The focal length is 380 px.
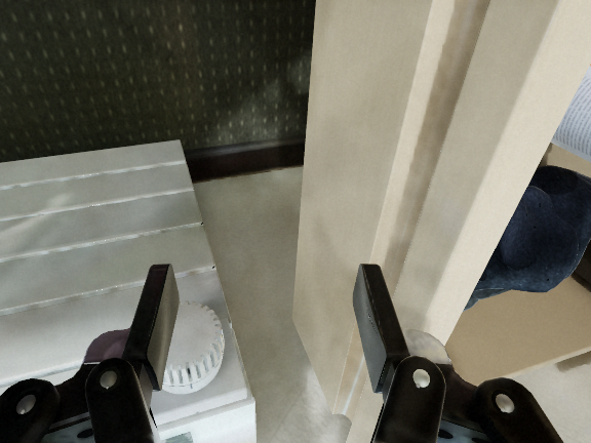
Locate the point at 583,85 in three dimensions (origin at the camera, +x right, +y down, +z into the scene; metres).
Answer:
(0.139, -0.066, 0.195)

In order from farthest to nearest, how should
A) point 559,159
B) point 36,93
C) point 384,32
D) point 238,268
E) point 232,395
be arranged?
point 36,93 → point 238,268 → point 559,159 → point 232,395 → point 384,32

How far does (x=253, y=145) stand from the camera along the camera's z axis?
818 mm

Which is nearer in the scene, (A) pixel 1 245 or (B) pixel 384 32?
(B) pixel 384 32

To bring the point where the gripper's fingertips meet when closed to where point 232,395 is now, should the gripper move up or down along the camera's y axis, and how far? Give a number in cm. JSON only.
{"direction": "down", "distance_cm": 10.9}

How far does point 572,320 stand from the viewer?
0.34 metres

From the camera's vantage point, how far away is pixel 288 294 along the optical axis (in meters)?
0.52

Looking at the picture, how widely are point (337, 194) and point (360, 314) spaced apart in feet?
0.30

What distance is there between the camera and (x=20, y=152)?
66.5cm

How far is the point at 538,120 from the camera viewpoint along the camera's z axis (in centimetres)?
10.7

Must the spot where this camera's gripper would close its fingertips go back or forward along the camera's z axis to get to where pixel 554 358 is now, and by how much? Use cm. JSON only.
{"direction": "forward", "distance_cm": 16.5}

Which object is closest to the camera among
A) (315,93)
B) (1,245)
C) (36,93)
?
(315,93)

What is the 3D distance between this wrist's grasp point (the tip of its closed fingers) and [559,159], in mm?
282

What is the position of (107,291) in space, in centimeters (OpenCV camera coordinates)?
(-18.3, 6.8, 35.4)

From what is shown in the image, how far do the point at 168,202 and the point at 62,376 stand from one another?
0.761 feet

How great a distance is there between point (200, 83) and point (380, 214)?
2.096ft

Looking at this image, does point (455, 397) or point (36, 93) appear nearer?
point (455, 397)

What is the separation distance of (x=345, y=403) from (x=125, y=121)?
64.4 cm

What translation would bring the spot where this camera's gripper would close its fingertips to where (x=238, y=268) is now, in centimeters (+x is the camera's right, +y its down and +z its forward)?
(-7.3, 5.1, 40.4)

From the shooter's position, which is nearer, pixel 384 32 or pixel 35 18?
pixel 384 32

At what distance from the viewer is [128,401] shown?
0.09 meters

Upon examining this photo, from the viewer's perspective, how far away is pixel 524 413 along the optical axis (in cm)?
9.3

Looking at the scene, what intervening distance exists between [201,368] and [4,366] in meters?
0.17

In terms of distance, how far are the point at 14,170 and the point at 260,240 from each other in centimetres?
36.2

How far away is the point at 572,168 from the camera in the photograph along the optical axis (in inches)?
12.83

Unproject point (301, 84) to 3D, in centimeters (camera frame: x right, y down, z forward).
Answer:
(1.0, -28.5, 79.0)

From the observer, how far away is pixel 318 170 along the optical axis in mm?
233
